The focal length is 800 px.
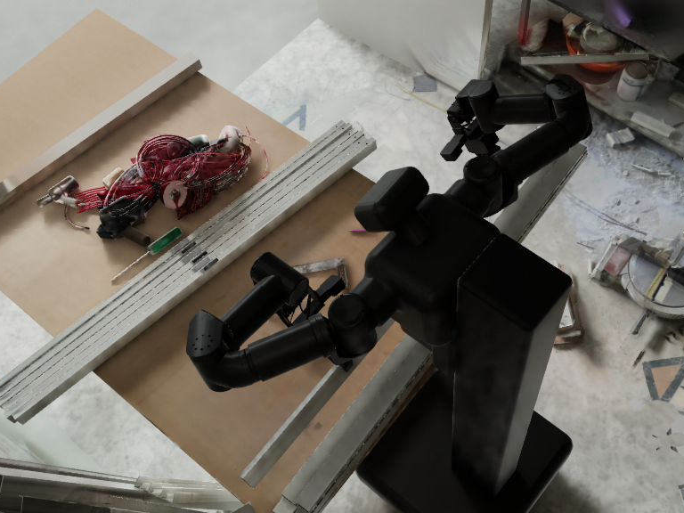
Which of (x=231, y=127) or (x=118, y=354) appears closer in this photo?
(x=118, y=354)

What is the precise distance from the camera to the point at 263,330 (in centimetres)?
225.1

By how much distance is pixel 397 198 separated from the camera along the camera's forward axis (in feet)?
5.335

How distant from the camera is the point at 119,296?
90.91 inches

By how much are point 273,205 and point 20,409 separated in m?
0.893

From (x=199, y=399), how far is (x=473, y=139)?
1028 mm

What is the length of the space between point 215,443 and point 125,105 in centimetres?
120.0

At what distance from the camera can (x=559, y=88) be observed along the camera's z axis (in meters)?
1.873

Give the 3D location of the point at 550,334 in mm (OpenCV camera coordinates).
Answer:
(439, 164, 1654)

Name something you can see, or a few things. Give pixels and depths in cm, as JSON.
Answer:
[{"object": "white profile", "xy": [337, 376], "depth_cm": 201.2}, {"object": "mitre saw", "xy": [654, 266], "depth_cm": 318.9}]

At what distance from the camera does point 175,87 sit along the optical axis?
273.9 centimetres

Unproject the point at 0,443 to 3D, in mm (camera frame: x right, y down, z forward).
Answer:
(-966, 531, 2304)

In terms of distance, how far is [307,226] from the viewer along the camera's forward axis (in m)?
2.406

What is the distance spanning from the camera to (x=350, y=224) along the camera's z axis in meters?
2.393

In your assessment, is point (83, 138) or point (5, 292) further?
point (83, 138)

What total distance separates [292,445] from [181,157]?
99.1 centimetres

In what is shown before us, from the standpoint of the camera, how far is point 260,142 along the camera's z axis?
2583mm

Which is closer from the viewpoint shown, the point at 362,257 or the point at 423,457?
the point at 362,257
